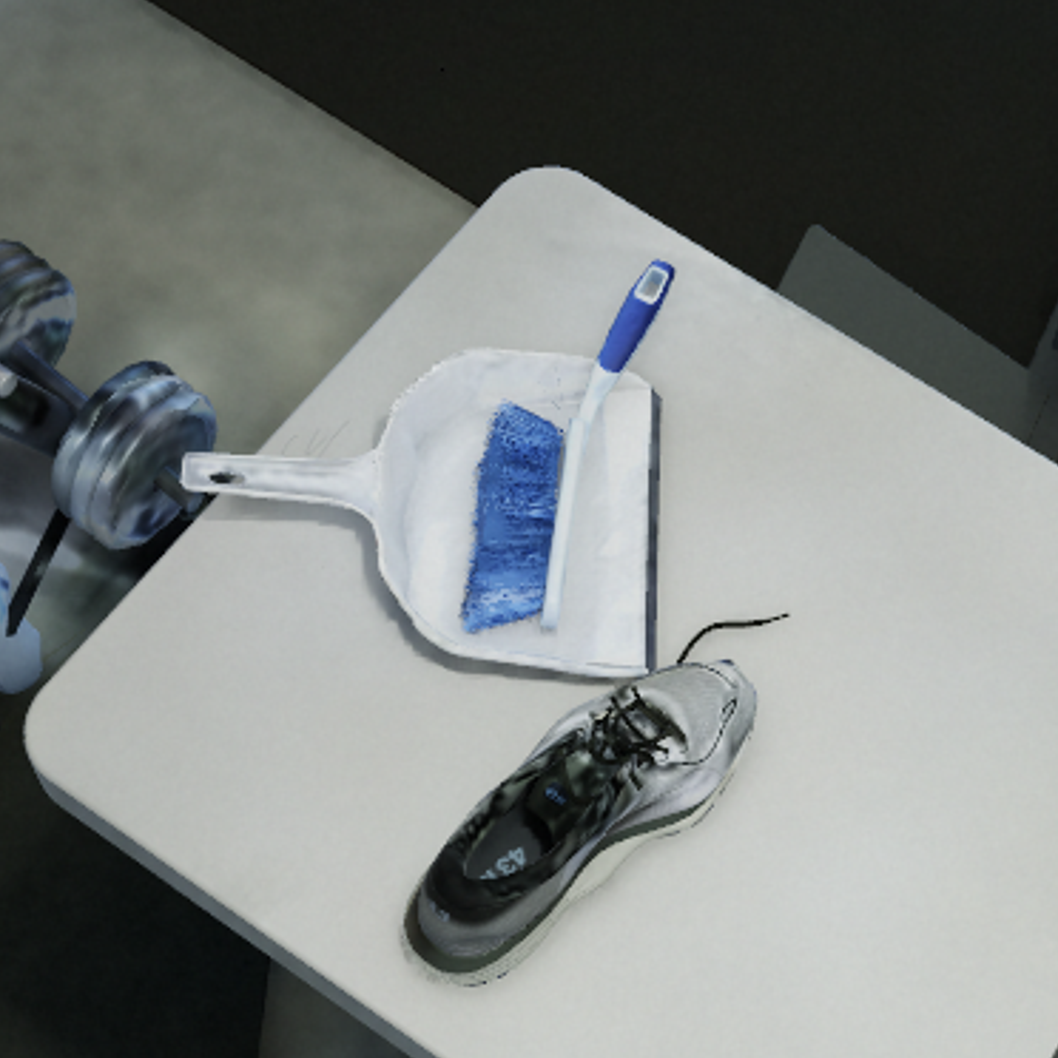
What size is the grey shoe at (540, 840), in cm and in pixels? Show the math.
Actual span ≈ 28.9 cm
Edges: (406, 947), (746, 676)
Span in the image = sqrt((746 - 406)^2 + (947 - 676)^2) = 435 px
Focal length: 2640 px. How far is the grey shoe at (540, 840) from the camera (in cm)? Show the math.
Distance = focal length * actual span / span in the image = 2640 * 28.9 / 435 = 175.4 cm
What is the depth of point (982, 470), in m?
1.916
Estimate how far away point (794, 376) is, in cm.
194.5
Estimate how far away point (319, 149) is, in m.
3.068
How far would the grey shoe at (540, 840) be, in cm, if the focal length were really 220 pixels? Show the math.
Distance = focal length * actual span / span in the image = 220 * 28.9 / 435 = 14.6 cm
